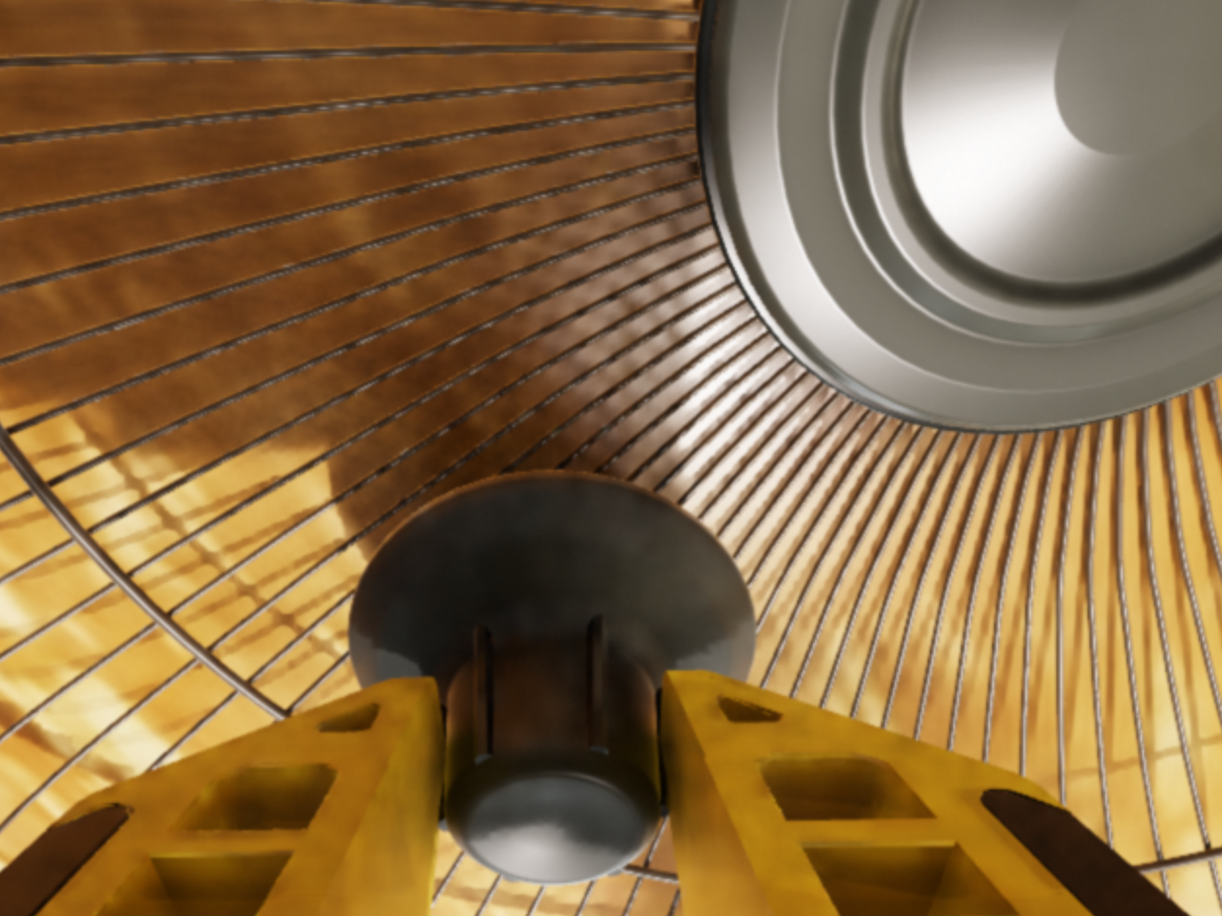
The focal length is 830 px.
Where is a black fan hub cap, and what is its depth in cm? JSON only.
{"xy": [572, 745], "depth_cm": 8.8}
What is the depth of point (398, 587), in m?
0.106
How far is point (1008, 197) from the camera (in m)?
0.106
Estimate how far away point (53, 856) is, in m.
0.062
